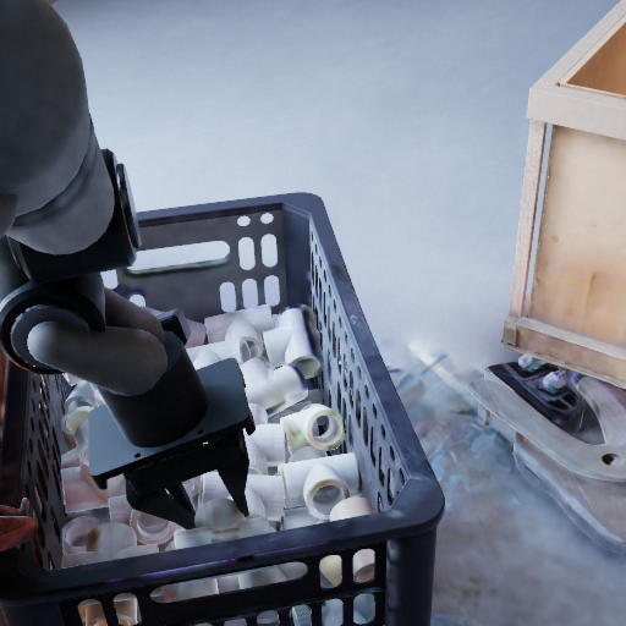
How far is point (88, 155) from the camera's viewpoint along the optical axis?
350 mm

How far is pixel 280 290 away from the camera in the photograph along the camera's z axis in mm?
890

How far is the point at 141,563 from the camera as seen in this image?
20.96 inches

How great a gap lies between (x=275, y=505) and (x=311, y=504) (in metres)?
0.029

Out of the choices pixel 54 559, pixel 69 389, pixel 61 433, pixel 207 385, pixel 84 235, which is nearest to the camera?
pixel 84 235

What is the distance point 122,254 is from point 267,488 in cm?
28.4

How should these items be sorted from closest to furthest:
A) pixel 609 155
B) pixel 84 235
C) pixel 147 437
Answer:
pixel 84 235, pixel 147 437, pixel 609 155

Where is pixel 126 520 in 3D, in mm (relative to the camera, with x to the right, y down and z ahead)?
(-137, 152, 701)

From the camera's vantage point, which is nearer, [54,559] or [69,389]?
[54,559]

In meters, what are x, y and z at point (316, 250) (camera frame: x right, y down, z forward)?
(0.003, -0.053, 0.809)

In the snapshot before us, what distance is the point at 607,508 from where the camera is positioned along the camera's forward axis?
0.806 meters

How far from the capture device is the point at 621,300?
2.558 feet

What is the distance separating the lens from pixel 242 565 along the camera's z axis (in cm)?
53.7

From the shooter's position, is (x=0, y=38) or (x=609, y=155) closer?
(x=0, y=38)

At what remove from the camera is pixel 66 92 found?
281 mm

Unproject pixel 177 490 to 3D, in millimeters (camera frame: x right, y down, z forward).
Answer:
(-91, 119, 642)

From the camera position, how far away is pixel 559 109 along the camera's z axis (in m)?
0.701

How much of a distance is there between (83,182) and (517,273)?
0.522m

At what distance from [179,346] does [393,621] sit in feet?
0.739

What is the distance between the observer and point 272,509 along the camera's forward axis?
0.719 meters

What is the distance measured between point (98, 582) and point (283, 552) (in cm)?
10.2

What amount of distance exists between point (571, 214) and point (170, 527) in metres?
0.394

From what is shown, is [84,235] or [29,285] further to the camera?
[29,285]
